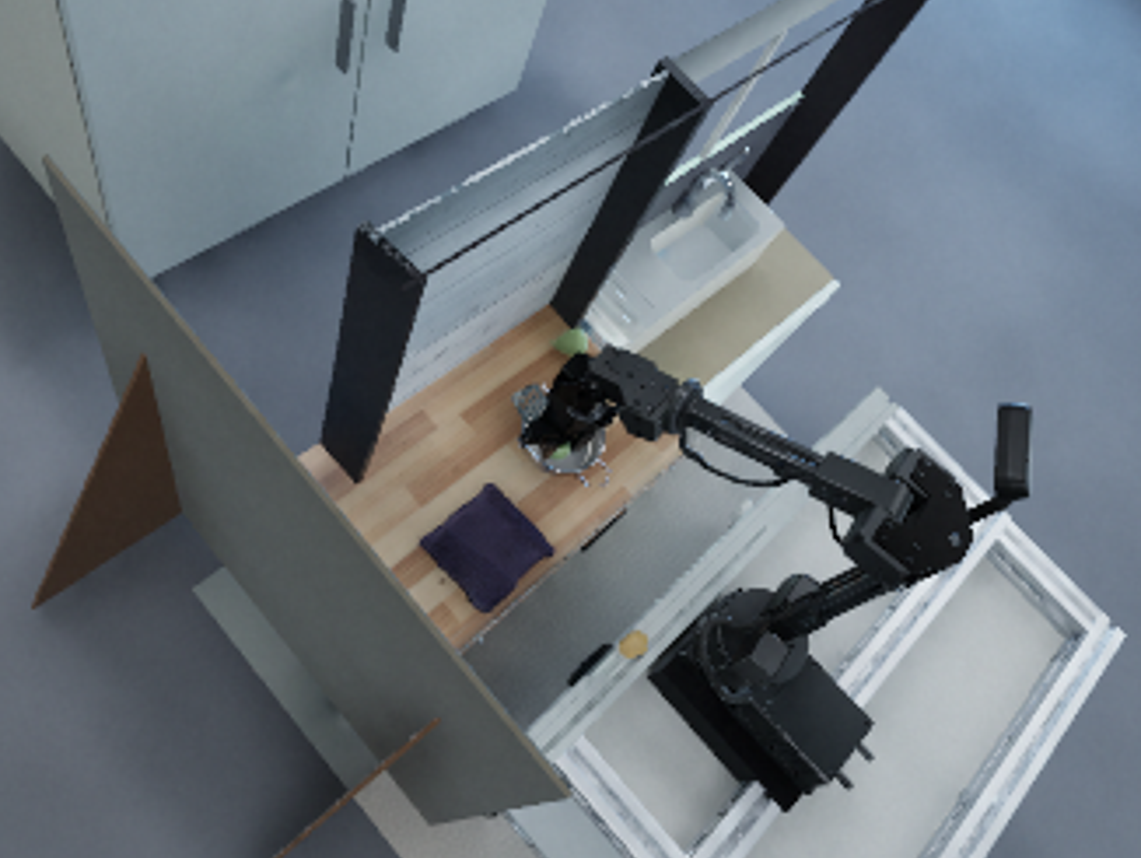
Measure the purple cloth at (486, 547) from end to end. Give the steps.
Physical span ≈ 10.4 cm
Endpoints: (451, 578), (524, 515)
Apparent span = √((524 − 451)² + (578 − 515)²) = 96 px
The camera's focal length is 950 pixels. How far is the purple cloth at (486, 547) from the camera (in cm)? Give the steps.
Distance from the camera = focal length × physical span / apparent span = 950 × 10.4 / 96 = 102.9 cm
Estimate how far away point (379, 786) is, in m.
1.36
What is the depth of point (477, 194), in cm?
73.5
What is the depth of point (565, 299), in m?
1.12
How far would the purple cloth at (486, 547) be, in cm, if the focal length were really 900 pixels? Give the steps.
Distance from the camera = focal length × physical span / apparent span = 900 × 10.4 / 96 = 97.5 cm
